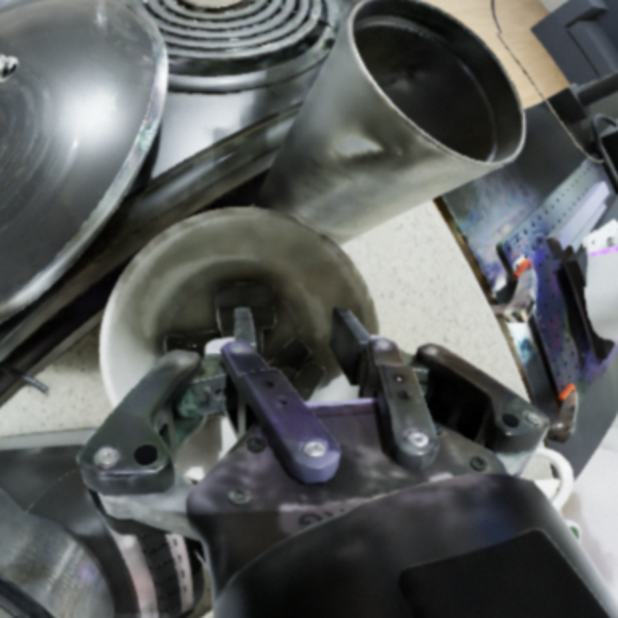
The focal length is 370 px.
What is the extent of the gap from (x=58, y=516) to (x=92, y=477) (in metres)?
0.124

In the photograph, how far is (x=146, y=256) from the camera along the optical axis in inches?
7.03

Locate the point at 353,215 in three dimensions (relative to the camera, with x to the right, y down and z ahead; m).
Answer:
(0.022, -0.045, 0.173)

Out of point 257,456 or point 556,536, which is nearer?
point 556,536

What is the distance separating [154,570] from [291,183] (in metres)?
0.233

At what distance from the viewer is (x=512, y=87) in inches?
4.74

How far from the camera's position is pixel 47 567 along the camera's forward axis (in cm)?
10.2

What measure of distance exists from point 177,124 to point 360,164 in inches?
6.24

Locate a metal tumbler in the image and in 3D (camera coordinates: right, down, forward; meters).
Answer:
(403, 103), at (0.053, -0.111, 0.174)

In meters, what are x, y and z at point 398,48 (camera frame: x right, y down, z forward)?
(0.045, -0.121, 0.139)

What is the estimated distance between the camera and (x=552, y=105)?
0.541 m

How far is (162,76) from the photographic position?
7.43 inches

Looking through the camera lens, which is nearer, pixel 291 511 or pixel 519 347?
pixel 291 511

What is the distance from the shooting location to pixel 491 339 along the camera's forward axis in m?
0.349

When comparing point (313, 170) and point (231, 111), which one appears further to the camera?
point (231, 111)

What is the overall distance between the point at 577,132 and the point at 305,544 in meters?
0.863

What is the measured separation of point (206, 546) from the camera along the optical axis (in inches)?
2.32

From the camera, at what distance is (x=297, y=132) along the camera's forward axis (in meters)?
0.156
